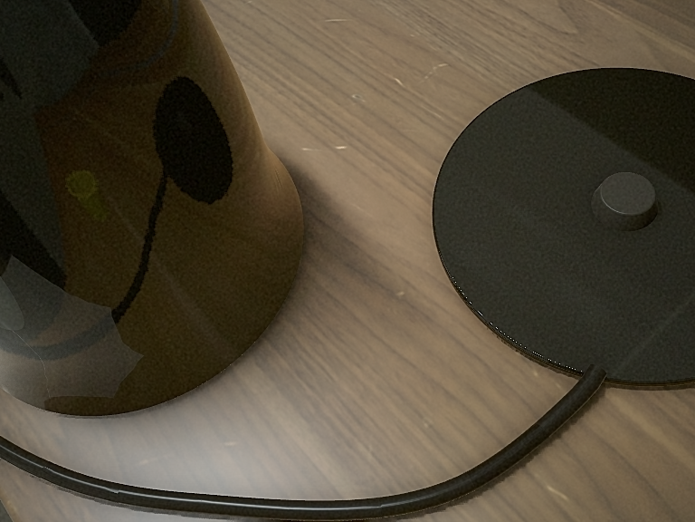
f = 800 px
the depth at the kettle power cable located at (565, 412)?
a) 68.9 cm b) 150.4 cm c) 328.3 cm d) 31.5 cm
d)
Does pixel (433, 362) fall at a range of less than 69 cm from the camera?
a) Yes b) No
a)
Camera-wise, pixel (152, 232) or pixel (336, 402), which is closer?
a) pixel (152, 232) b) pixel (336, 402)
a)
